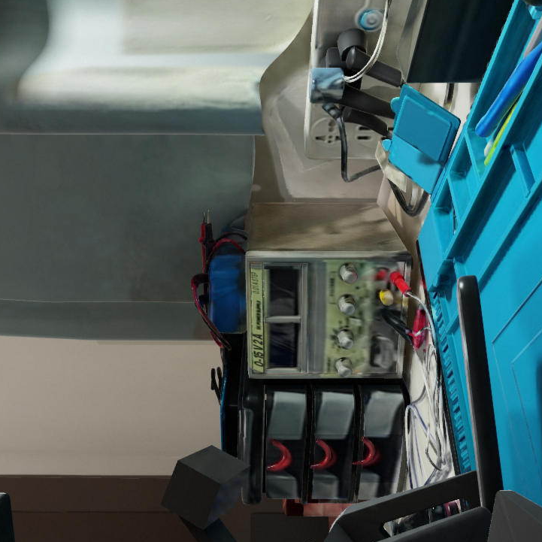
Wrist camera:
estimated depth of the surface at (57, 416): 62.8 inches.
the dc power supply at (335, 254) depth value: 20.7 inches.
depth reading for the surface at (306, 140): 22.9 inches.
nearer of the surface at (521, 210) and the surface at (184, 356): The surface at (521, 210).
3D distance between the dc power supply at (335, 254) and the surface at (57, 416): 52.1 inches.
camera range to the surface at (293, 280): 20.9 inches.
